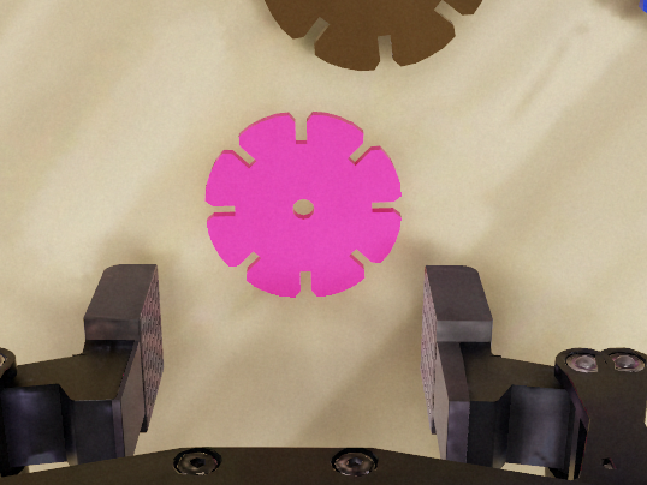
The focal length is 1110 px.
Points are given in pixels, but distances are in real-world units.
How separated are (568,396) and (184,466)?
52mm

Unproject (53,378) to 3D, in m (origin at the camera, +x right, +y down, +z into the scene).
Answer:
(-0.035, 0.017, 0.141)

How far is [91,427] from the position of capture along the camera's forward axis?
0.453 ft

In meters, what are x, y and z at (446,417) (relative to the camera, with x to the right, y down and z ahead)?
(0.015, 0.022, 0.139)

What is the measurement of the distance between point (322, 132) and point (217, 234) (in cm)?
2.5

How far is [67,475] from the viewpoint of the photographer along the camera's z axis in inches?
4.39

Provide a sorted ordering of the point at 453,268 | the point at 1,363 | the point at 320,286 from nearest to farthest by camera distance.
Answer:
1. the point at 1,363
2. the point at 453,268
3. the point at 320,286

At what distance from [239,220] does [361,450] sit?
0.072m

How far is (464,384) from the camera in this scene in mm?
140

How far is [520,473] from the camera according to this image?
4.42 inches

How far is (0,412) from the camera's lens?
0.140m

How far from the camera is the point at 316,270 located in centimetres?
18.5

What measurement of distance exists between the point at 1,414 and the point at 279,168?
0.199 ft

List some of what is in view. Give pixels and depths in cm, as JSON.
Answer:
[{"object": "pink snowflake block", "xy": [321, 180], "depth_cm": 17.9}]

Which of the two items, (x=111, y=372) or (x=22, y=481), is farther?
(x=111, y=372)

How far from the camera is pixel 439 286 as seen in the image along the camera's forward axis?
15.9cm

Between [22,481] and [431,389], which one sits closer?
[22,481]

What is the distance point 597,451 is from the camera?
122 millimetres
